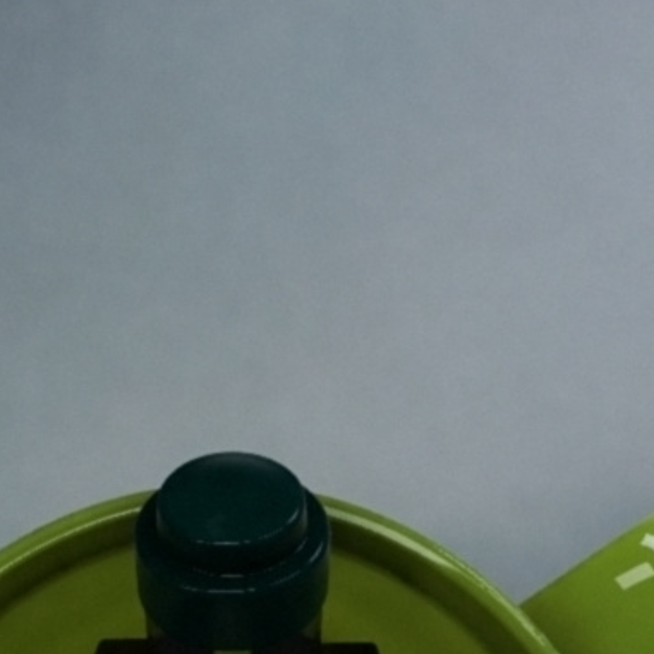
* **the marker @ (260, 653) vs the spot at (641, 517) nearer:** The marker @ (260, 653).
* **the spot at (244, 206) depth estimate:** 25.4 centimeters.
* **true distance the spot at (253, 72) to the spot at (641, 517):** 12.3 centimeters.
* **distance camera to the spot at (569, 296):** 25.0 centimeters.
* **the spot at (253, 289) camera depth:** 24.7 centimeters.
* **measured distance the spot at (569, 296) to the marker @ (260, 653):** 14.8 centimeters.
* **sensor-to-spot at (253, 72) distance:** 26.7 centimeters.
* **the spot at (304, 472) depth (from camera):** 23.3 centimeters.
